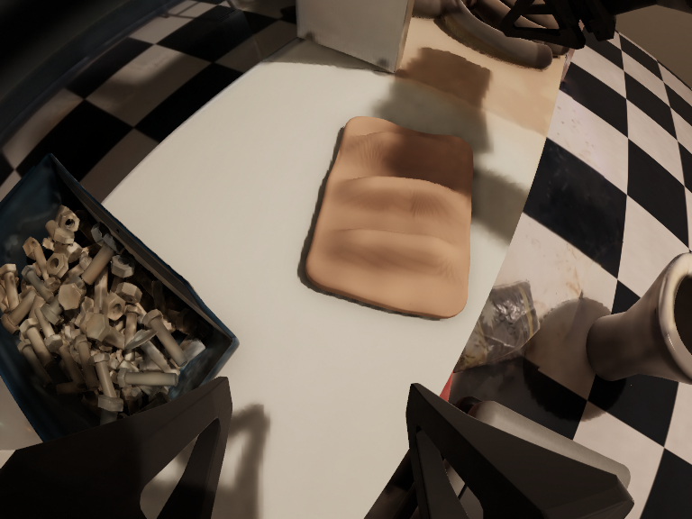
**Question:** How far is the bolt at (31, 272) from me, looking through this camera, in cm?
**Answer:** 15.8cm

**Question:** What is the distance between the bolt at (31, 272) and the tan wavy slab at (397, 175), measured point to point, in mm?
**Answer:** 255mm

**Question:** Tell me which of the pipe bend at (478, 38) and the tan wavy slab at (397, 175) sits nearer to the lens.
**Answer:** The tan wavy slab

